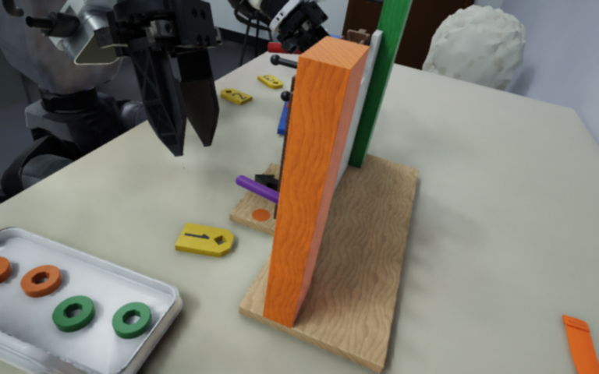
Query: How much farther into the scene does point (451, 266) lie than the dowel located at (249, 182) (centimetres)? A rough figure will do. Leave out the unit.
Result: 15
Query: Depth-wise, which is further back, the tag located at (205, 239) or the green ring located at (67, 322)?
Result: tag
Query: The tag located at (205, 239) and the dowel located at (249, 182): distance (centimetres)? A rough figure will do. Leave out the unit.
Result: 15
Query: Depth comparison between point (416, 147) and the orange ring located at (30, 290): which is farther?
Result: point (416, 147)
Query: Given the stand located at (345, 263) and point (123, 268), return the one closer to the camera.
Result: point (123, 268)
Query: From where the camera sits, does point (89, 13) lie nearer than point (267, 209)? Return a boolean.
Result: true
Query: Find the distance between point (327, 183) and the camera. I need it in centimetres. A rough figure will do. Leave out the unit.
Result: 23
